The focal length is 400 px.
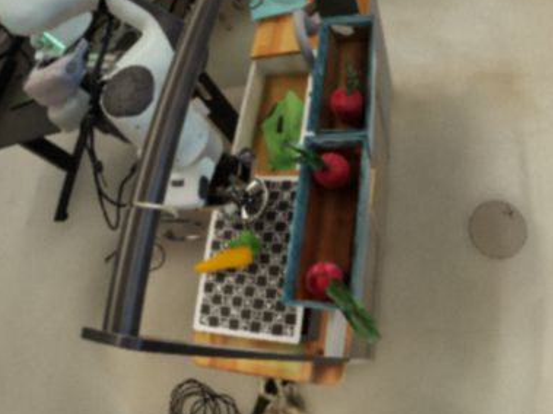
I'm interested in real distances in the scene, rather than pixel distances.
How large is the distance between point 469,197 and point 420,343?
49.8 cm

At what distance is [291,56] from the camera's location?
933mm

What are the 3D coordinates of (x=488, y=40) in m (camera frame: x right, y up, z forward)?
(0.846, 0.715, 1.398)

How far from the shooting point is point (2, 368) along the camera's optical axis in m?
1.677

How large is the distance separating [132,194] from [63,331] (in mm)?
1716

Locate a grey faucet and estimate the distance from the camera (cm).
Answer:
[299,16], 65.1 cm

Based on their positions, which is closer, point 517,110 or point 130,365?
point 517,110

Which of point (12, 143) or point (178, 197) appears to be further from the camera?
point (12, 143)

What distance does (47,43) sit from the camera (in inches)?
36.66

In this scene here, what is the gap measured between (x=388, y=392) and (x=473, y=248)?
1.706 feet

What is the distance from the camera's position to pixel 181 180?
0.530 m

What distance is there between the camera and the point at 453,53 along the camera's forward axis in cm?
142.7

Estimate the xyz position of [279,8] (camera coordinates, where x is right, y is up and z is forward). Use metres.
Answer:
(0.002, 0.533, 0.984)

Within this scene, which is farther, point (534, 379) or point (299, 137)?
point (534, 379)

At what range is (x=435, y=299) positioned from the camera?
112.7 centimetres

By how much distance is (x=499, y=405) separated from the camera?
939mm

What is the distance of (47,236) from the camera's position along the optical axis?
6.035 feet

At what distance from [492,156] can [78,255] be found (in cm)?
176.8

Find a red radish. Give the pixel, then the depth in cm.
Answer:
[340,105], 62.1 cm
